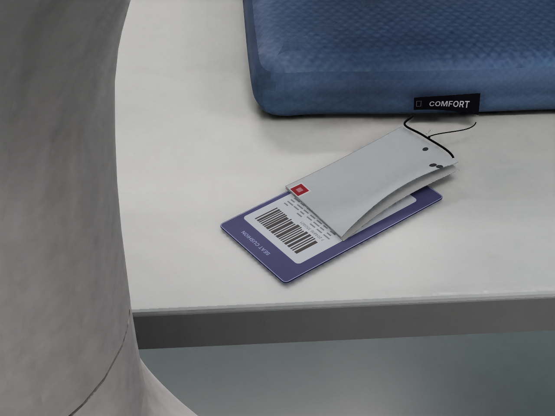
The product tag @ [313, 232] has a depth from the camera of 0.523 m.
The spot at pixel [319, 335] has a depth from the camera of 0.499 m.
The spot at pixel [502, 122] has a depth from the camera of 0.601 m.
